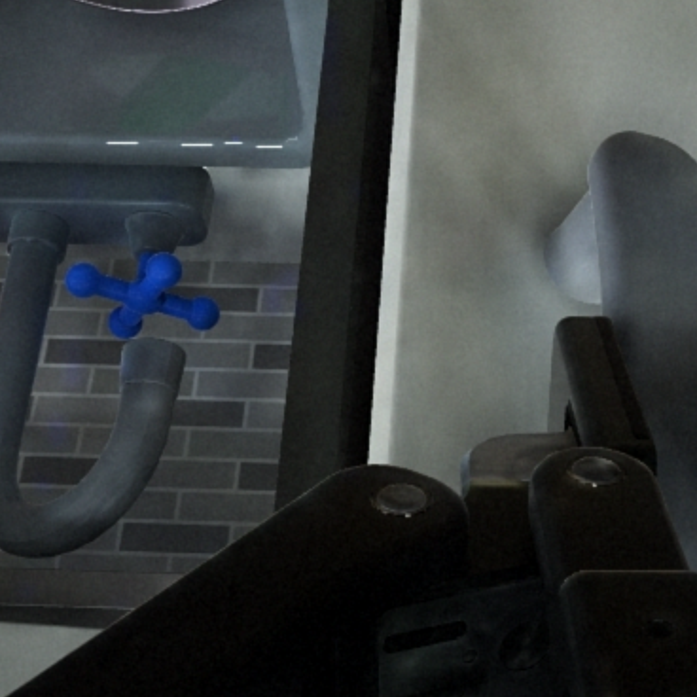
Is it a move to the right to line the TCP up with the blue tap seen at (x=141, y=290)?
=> No
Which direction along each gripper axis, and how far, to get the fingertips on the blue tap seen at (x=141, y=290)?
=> Left 145 mm / down 126 mm / forward 342 mm
